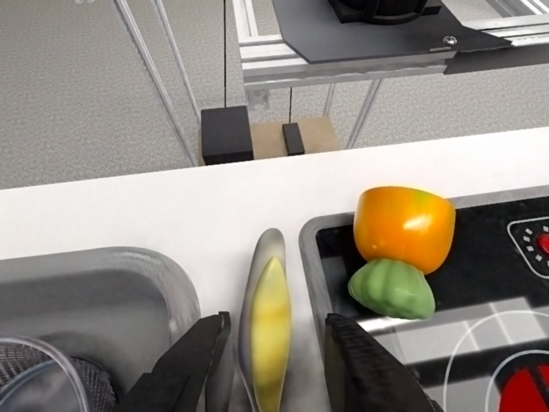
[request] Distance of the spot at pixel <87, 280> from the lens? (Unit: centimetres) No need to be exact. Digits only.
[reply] 12
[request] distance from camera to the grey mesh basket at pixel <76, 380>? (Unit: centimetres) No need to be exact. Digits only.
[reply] 11
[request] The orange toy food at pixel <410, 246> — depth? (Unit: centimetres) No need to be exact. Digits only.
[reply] 9
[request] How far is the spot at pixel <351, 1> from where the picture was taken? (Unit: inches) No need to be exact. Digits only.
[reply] 8
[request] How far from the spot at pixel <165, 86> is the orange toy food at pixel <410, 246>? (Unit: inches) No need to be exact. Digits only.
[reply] 54
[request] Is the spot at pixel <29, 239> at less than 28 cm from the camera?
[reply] yep
